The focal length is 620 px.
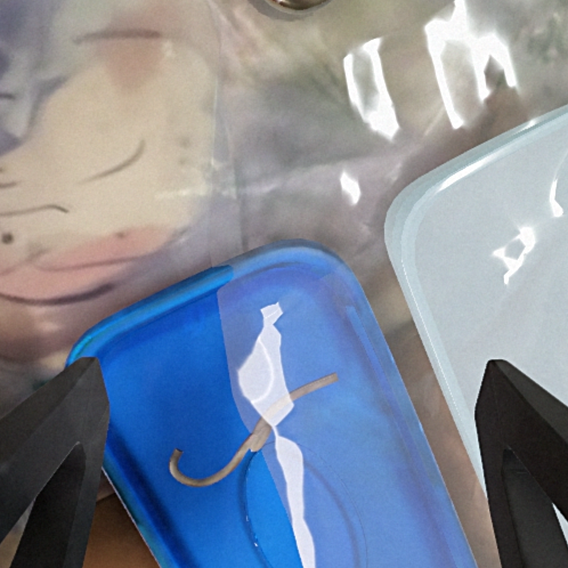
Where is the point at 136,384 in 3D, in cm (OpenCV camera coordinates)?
(-4.9, 3.3, 20.3)

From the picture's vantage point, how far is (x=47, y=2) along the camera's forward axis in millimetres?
174

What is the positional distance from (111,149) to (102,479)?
0.111m

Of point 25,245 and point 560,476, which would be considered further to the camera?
point 25,245

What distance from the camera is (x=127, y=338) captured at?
199 millimetres

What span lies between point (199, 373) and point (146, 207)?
0.057 metres

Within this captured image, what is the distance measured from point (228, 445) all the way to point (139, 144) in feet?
0.343

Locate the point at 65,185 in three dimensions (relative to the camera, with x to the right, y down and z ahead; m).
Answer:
(-0.066, -0.030, 0.186)

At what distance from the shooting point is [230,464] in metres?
0.214

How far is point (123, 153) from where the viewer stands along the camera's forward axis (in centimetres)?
18.7

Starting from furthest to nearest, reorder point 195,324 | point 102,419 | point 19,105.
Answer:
point 195,324
point 19,105
point 102,419

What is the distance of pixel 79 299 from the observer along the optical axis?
19.5 cm

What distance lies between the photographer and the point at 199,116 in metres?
0.188

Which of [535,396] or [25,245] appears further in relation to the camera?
[25,245]

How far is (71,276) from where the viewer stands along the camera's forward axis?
19.3 centimetres

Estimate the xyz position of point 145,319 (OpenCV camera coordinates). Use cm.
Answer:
(-4.4, 1.1, 19.4)

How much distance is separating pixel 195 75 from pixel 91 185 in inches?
1.78

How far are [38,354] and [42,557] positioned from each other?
115 millimetres

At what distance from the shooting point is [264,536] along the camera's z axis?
0.224 metres

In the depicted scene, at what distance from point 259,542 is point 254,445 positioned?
0.129ft

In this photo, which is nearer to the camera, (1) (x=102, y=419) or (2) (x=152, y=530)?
(1) (x=102, y=419)

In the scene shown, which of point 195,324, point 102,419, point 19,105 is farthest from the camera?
point 195,324

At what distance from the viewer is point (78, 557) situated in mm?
98
